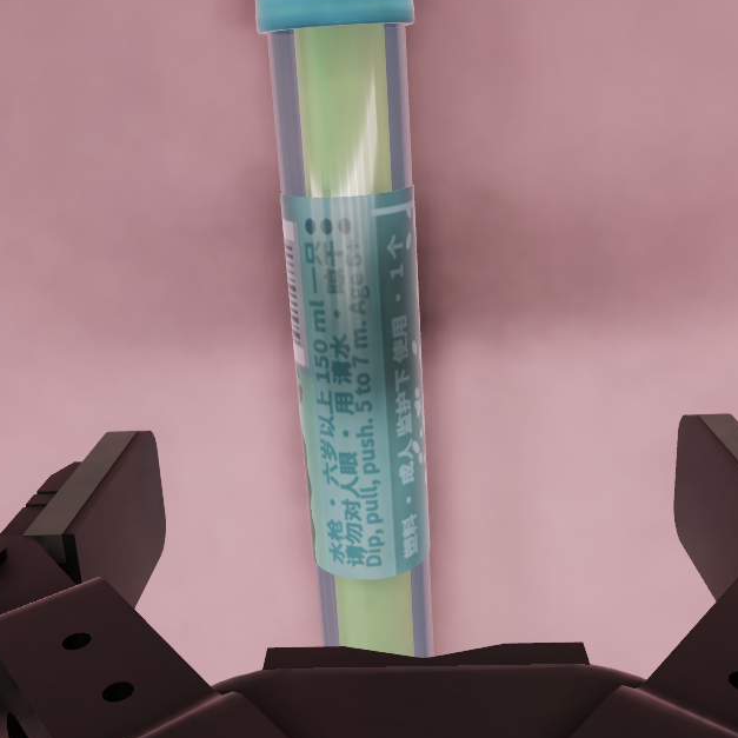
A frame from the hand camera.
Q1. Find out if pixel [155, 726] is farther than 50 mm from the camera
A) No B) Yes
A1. B

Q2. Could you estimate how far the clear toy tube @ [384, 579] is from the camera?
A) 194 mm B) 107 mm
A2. A

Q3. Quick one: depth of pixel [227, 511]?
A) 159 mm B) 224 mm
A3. B

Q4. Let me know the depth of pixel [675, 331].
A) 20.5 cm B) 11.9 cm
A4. A

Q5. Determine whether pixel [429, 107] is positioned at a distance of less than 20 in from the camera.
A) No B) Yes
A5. B

